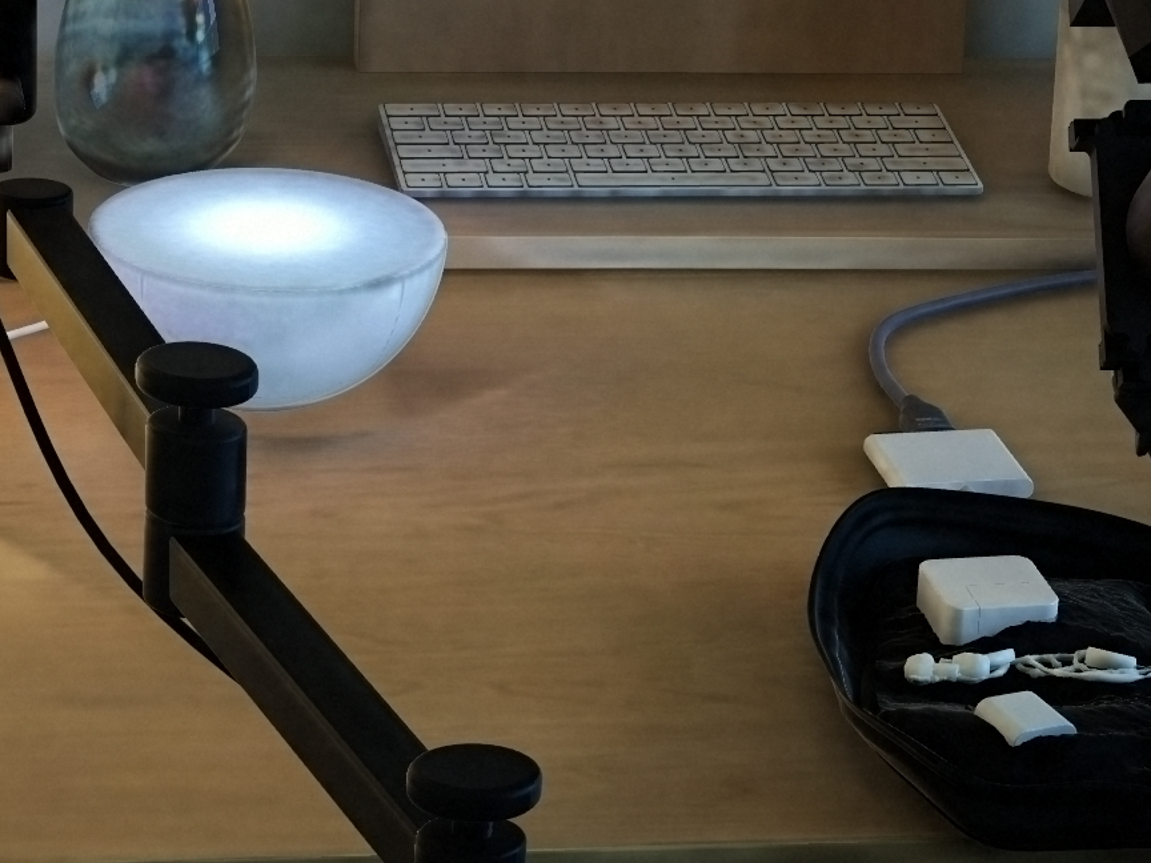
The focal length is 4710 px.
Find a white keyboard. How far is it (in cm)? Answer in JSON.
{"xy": [497, 136], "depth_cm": 222.1}
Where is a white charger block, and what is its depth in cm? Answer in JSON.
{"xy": [951, 602], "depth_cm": 173.6}
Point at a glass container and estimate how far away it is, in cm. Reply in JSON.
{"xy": [115, 99], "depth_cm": 212.3}
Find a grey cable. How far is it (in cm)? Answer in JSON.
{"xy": [915, 412], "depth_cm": 196.9}
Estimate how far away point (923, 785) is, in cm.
162.8
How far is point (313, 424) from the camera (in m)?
1.960
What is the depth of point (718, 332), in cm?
207.6
